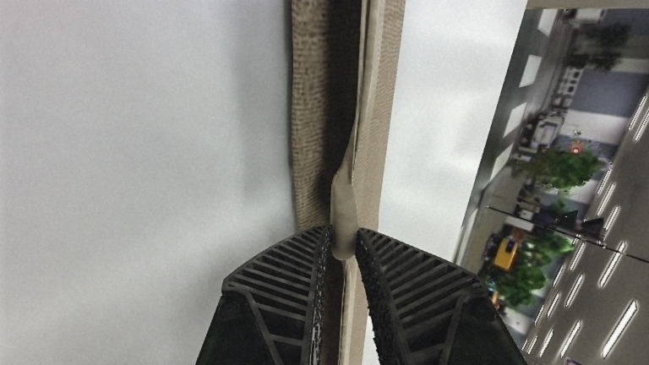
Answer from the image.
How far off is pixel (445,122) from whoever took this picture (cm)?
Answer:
approximately 28.5 cm
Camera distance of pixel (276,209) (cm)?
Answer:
approximately 13.9 cm
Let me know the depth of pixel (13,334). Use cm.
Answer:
approximately 7.7 cm
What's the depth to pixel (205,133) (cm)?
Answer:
approximately 10.0 cm
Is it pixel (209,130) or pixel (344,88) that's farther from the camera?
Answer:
pixel (344,88)
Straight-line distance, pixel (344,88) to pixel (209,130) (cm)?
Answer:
approximately 6.5 cm
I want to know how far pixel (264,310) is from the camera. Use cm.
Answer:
approximately 7.4 cm
